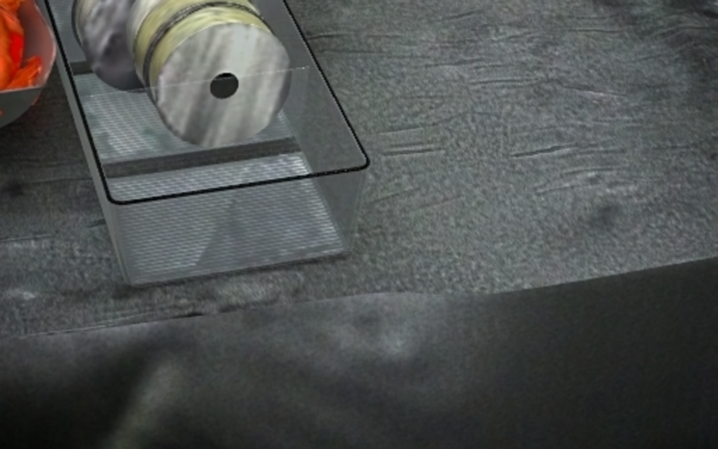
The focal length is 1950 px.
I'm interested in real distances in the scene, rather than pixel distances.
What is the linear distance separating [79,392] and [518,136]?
0.292 m

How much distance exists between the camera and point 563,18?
1191 mm

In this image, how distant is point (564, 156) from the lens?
1.065m

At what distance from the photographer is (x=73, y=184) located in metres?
1.034

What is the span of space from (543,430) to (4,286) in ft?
0.954

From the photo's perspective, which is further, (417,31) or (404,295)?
(417,31)

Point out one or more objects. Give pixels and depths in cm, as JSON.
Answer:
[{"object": "whitish spool", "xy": [138, 17], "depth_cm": 106.3}, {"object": "clear box", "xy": [312, 197], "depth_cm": 95.0}, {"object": "orange filled bowl", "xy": [39, 31], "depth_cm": 107.5}, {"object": "yellow spool", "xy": [139, 48], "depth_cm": 105.1}]

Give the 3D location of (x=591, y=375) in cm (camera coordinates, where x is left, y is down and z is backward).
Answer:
(-12.1, 7.9, -101.8)

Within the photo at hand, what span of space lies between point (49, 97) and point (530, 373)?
0.320 m

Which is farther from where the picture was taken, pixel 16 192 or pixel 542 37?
pixel 542 37

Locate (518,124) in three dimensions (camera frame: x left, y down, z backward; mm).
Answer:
(-89, -56, -1092)

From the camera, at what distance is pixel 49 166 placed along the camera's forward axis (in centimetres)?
104.8

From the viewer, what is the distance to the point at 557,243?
999mm

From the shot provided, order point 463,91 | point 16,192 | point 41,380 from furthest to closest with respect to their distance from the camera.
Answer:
point 463,91 > point 16,192 > point 41,380

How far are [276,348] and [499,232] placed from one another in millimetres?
135

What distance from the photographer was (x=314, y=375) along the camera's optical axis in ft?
3.182

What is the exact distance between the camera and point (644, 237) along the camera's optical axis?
1004mm

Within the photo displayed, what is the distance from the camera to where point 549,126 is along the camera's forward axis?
109.0 centimetres
